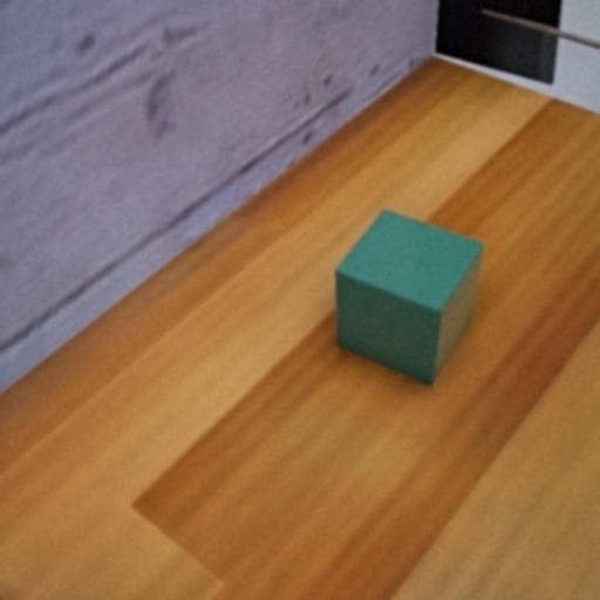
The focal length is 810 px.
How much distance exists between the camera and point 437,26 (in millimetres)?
311

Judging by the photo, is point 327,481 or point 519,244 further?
point 519,244

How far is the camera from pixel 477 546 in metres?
0.178

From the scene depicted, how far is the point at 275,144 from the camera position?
0.262 meters

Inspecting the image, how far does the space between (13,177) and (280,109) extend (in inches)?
3.84

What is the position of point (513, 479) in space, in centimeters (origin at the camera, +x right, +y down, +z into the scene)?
(5.0, 4.2, 18.9)

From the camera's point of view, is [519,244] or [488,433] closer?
[488,433]

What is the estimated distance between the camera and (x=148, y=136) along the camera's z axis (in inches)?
8.42

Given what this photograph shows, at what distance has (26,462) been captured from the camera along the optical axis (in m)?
0.198

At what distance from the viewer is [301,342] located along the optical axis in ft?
0.724

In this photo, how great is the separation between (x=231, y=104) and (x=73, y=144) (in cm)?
5.7

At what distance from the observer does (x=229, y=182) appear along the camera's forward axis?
251mm

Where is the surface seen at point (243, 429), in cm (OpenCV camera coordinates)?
(-1.4, 3.2, 20.2)

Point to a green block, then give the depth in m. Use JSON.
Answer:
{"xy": [431, 272], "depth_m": 0.194}

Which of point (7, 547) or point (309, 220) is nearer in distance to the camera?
point (7, 547)

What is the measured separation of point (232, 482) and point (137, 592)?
33 mm

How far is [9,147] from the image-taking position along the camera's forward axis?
0.593 feet

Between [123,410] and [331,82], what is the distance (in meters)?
0.132
